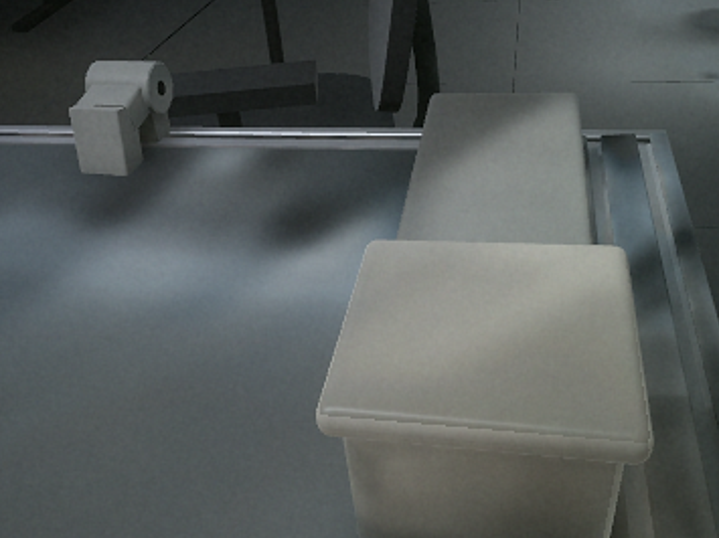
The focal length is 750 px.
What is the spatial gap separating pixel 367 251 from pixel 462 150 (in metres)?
0.157

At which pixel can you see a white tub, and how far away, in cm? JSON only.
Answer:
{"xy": [481, 375], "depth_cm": 22.2}

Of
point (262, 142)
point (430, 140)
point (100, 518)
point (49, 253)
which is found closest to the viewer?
point (100, 518)

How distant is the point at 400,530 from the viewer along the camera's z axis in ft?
0.815

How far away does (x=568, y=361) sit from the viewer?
22.3 cm

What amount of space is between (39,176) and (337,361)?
0.404 metres

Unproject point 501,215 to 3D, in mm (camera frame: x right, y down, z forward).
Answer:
(67, -25, 362)

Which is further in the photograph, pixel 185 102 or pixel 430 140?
pixel 185 102

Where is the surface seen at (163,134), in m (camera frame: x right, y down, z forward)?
(-0.153, -0.105, 0.584)

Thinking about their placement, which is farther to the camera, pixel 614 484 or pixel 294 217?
pixel 294 217

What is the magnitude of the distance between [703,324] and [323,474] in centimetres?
19.0

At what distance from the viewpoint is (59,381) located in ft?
1.220

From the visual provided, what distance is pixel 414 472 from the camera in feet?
0.749

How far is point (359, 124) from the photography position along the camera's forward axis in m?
1.242

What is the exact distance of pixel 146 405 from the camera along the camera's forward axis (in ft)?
1.161

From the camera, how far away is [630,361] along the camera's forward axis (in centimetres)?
22.1

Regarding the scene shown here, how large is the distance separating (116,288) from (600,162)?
0.315 meters

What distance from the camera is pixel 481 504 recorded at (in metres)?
0.232
